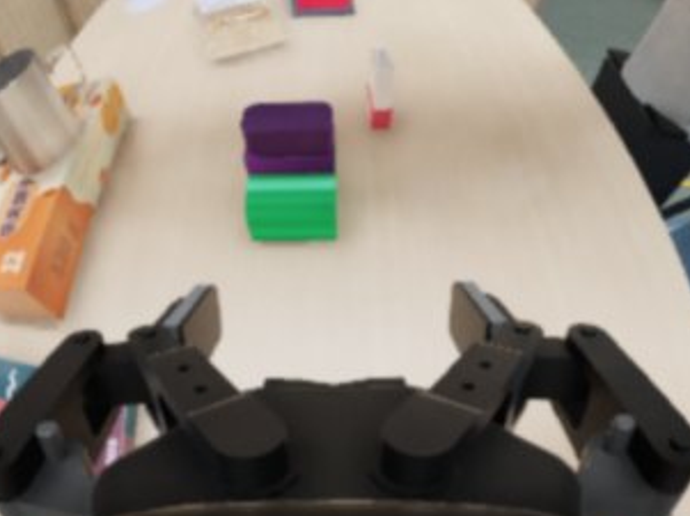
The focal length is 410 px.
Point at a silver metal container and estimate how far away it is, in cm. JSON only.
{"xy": [40, 122], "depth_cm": 24.9}
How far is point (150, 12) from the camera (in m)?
0.521
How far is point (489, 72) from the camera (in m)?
0.420
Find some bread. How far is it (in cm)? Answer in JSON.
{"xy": [241, 5], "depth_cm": 41.7}
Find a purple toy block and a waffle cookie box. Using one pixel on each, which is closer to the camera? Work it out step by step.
Purple toy block: at (283, 124), depth ≈ 25.5 cm
Waffle cookie box: at (8, 255), depth ≈ 22.8 cm
Compare the depths: 22.8 < 25.5
Closer: waffle cookie box
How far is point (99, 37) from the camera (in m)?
0.490
